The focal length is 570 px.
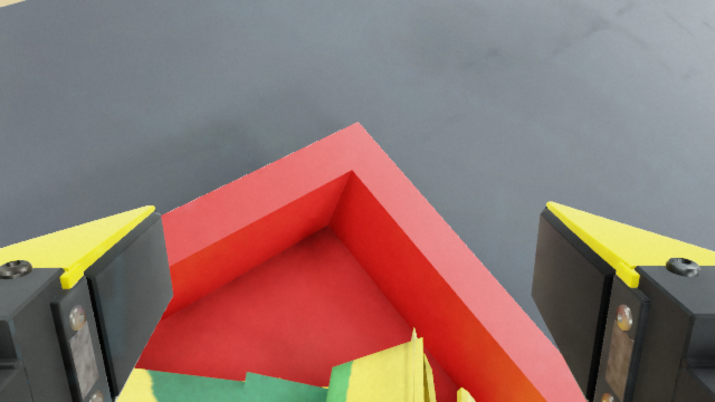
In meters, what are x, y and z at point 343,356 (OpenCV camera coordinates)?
(-0.007, 0.077, 0.279)

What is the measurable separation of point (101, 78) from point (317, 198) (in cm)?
16.2

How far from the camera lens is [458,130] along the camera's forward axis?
0.389 metres

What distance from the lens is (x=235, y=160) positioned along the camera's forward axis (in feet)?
1.078

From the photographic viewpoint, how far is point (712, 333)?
0.063 meters

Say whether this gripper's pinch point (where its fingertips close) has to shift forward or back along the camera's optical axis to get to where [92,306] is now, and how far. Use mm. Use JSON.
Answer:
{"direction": "back", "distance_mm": 32}

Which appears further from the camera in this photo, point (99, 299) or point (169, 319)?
point (169, 319)

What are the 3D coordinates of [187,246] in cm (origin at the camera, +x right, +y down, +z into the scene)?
(-6.9, 1.8, 23.0)

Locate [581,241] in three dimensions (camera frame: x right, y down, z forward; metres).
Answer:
(0.035, 0.006, 0.090)

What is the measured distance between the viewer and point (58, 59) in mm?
334

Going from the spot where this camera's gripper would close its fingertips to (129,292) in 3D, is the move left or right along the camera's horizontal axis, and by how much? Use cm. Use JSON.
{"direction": "left", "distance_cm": 3.5}

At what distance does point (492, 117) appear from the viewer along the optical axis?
1.324ft

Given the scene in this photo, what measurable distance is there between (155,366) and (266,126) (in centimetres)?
15.5

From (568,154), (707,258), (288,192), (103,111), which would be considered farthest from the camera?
(568,154)

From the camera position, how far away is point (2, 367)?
6.4 centimetres

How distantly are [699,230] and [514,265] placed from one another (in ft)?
0.516

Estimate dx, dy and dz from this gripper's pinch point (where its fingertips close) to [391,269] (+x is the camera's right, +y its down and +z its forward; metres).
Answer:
(0.018, 0.023, 0.174)

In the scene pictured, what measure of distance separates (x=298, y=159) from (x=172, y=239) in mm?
70

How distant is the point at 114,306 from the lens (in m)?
0.085

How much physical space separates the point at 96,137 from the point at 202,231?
121 mm

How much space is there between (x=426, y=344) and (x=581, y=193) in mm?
170

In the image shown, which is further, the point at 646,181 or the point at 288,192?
the point at 646,181

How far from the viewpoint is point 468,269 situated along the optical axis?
260 millimetres

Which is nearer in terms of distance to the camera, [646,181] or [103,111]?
[103,111]

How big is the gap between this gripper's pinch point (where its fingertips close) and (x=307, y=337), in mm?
179

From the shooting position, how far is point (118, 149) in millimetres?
313

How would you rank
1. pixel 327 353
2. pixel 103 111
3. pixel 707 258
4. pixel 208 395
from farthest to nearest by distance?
pixel 103 111
pixel 327 353
pixel 208 395
pixel 707 258
